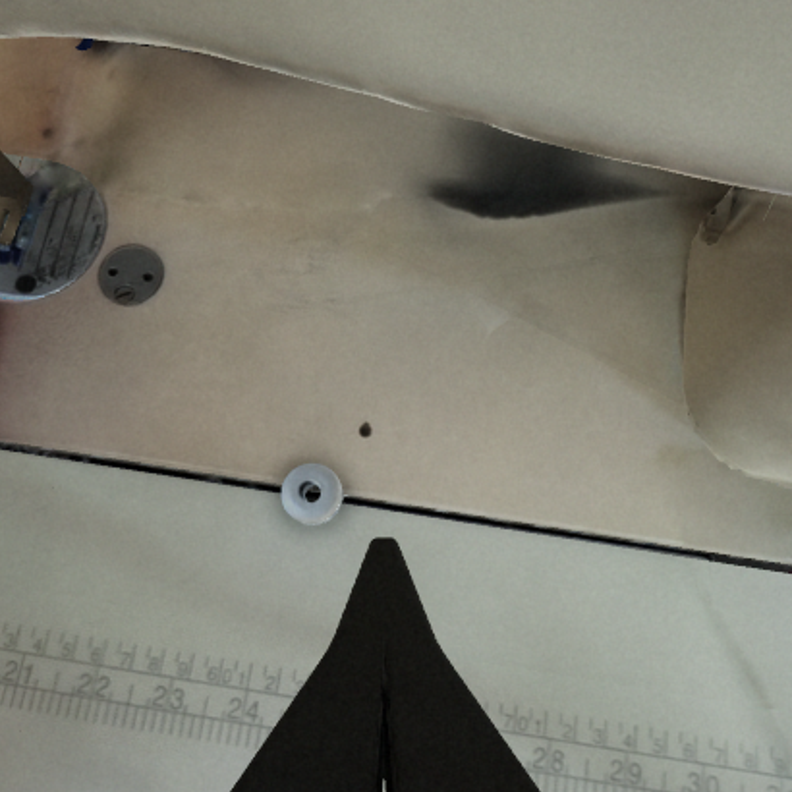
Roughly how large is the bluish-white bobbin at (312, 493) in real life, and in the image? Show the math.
Actual size ≈ 2.1 cm
Edge pixels: (312, 463), (312, 524)
Apparent size = 524 - 463 = 61 px
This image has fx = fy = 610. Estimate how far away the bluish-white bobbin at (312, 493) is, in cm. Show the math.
Depth = focal length * actual size / apparent size = 610 * 2.1 / 61 = 21.0 cm
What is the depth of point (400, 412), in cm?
22.6
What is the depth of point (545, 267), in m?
0.24
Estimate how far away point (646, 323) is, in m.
0.23
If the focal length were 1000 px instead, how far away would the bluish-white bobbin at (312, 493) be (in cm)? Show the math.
Depth = focal length * actual size / apparent size = 1000 * 2.1 / 61 = 34.4 cm
